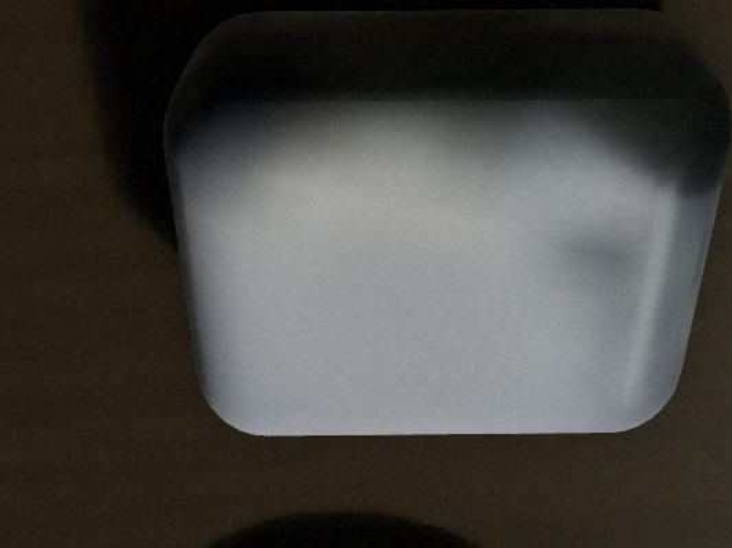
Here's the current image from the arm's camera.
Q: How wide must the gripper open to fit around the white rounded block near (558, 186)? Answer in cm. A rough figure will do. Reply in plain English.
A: It's about 6 cm across.
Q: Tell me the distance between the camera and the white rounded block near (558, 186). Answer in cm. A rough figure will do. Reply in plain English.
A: Estimated at 11 cm.
